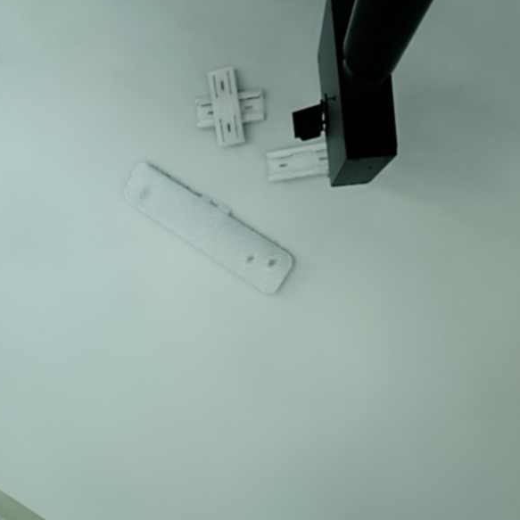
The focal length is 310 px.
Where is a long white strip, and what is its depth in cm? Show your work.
Position in the image: (186, 221)
Endpoints: (132, 173), (286, 275)
Size in pixels = √((286 - 132)² + (275 - 173)²) = 185 px
Physical size ≈ 30.4 cm
Distance from the camera = focal length × physical size / size in pixels = 310 × 30.4 / 185 = 50.9 cm
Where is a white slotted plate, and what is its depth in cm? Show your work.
Position in the image: (305, 156)
Endpoints: (295, 148), (300, 176)
Size in pixels = √((300 - 295)² + (176 - 148)²) = 28 px
Physical size ≈ 4.1 cm
Distance from the camera = focal length × physical size / size in pixels = 310 × 4.1 / 28 = 45.4 cm
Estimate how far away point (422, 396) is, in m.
0.46
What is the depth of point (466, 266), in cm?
42.7
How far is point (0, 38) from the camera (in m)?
0.54
